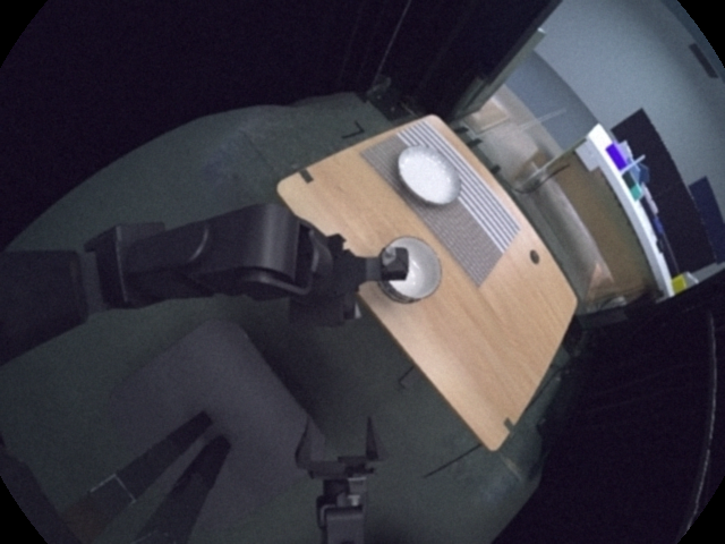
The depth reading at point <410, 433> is 114.5 cm.
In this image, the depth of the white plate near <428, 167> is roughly 71.3 cm.
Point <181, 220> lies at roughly 111.5 cm from the camera.
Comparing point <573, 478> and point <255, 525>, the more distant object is point <573, 478>.
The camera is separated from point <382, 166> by 67.4 cm.
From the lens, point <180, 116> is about 116.2 cm away.
